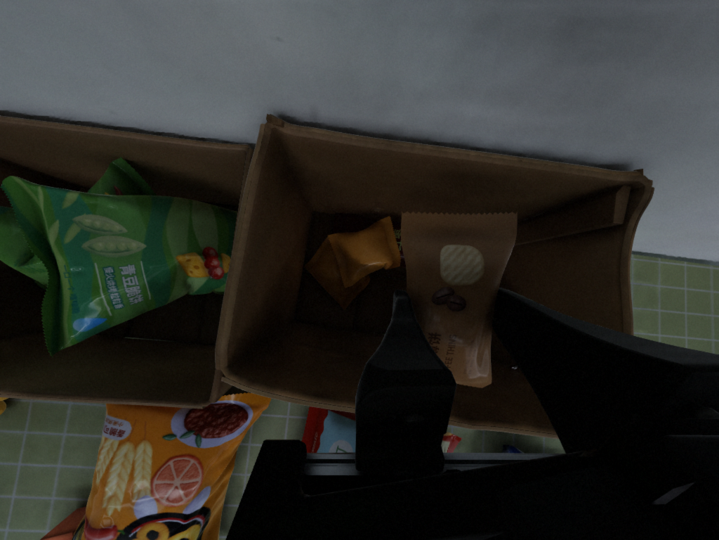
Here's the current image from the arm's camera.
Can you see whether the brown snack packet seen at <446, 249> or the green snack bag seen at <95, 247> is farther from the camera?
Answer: the green snack bag
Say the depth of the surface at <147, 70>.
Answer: 12.4 cm
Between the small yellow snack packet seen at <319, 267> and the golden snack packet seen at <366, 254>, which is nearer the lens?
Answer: the golden snack packet
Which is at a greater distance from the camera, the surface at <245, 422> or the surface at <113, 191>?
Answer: the surface at <245, 422>
